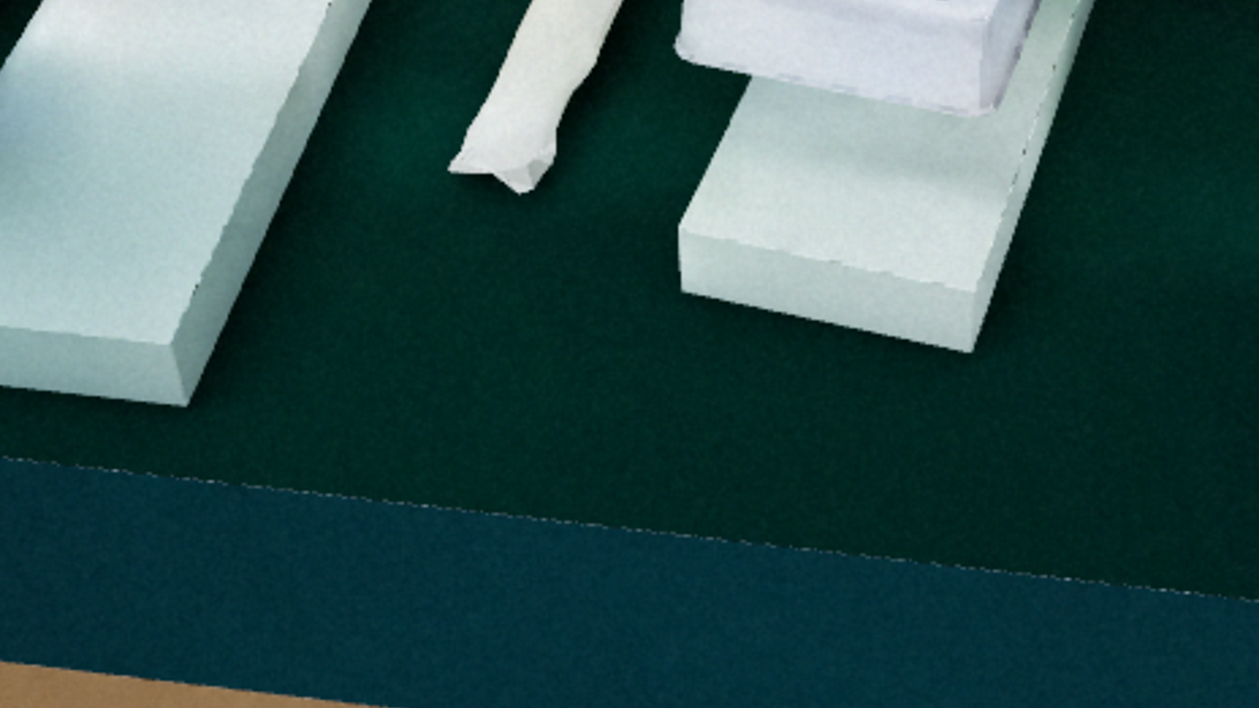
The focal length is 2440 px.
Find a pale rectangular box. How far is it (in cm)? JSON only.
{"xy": [204, 71], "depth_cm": 90.3}
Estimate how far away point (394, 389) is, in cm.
84.0
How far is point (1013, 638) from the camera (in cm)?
76.2
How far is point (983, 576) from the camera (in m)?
0.78
